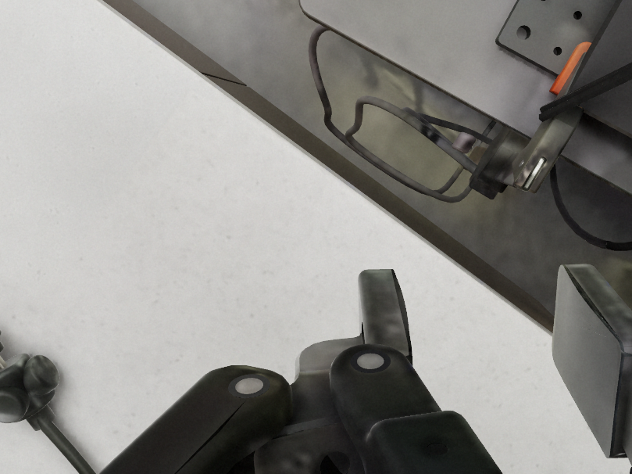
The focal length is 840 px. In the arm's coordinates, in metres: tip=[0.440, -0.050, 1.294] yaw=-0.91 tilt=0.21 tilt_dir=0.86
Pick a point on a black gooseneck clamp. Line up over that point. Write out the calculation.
Black gooseneck clamp: pixel (33, 389)
Spot straight below the gripper: (367, 139)
Offset right in the picture: about -0.222 m
Offset up in the picture: about -0.121 m
Picture right, in the arm's axes = (cos(yaw), sin(yaw)) = (cos(-0.91), sin(-0.91)) = (0.614, -0.790)
Picture up, in the arm's axes = (-sin(yaw), cos(yaw)) = (0.790, 0.614)
Move = offset right * picture right + offset up * picture up = -0.222 * (0.614, -0.790) + (-0.121) * (0.790, 0.614) = (-0.232, 0.101) m
Target = tip + move = (0.440, -0.050) + (-0.232, 0.101) = (0.208, 0.051) m
Length of the move = sqrt((-0.232)^2 + 0.101^2) = 0.253 m
Lined up to begin with (within 0.02 m)? 0.253 >= 0.02, so no
